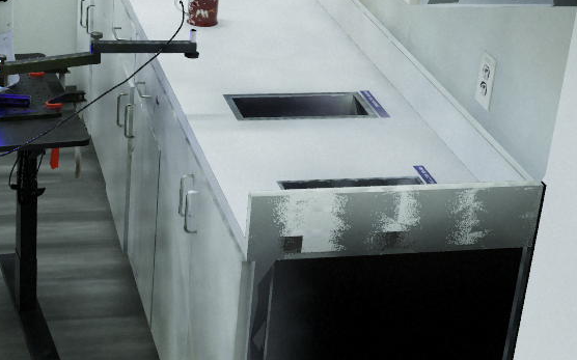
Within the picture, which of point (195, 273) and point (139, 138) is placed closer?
point (195, 273)

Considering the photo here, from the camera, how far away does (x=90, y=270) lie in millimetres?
4081

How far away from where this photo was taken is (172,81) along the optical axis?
3256mm

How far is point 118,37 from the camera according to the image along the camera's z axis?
4.026 m

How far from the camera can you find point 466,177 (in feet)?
9.461

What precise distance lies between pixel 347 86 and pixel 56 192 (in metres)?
1.580

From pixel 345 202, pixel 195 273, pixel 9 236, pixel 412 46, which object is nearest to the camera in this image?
pixel 345 202

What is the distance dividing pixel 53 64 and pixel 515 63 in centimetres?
102.9

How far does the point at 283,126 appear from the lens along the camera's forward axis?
305.9 centimetres

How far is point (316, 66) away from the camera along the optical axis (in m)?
3.439

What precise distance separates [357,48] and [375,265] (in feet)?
3.623

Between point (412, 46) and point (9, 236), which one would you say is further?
point (9, 236)

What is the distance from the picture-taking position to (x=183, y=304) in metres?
3.153

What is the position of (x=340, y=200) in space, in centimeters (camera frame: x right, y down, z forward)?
(10.2, 4.0, 252.9)

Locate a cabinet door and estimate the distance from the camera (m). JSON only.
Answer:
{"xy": [140, 257], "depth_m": 3.743}

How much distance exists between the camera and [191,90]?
10.532ft

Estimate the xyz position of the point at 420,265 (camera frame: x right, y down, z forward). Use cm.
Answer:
(27.0, 17.4, 266.6)

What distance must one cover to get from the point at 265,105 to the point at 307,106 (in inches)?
4.36
